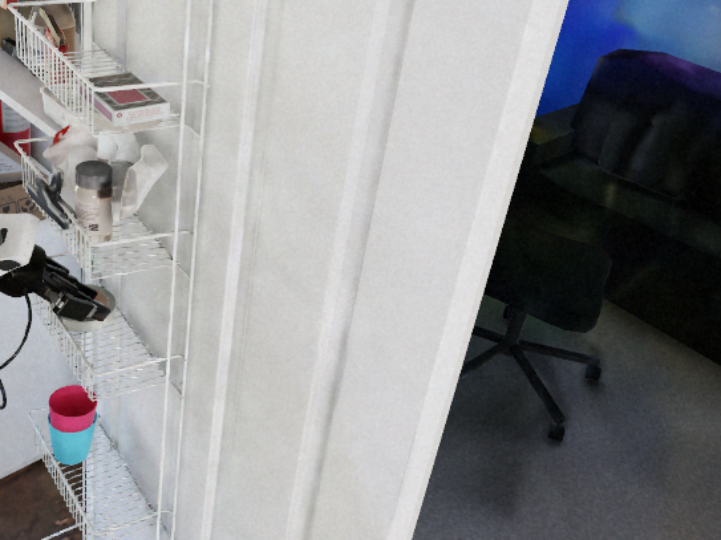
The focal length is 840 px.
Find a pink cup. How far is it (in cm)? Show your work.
Pixel: (69, 409)
Endpoints: (49, 408), (96, 408)
Apparent span = 96 - 49 = 47 px
Real span ~ 7.4 cm
Distance = focal length * real span / apparent span = 840 * 7.4 / 47 = 132.3 cm
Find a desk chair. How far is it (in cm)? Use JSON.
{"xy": [519, 272], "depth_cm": 269.8}
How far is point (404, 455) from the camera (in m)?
0.764
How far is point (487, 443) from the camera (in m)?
2.712
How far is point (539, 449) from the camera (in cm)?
273.0
